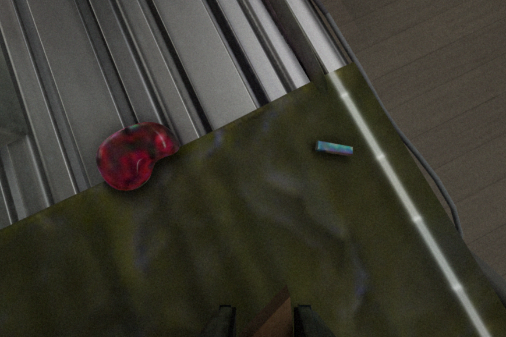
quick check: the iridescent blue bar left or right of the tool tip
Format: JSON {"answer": "right"}
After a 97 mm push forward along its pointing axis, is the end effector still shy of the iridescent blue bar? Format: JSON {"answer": false}
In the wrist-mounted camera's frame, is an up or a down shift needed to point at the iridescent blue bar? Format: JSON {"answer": "up"}
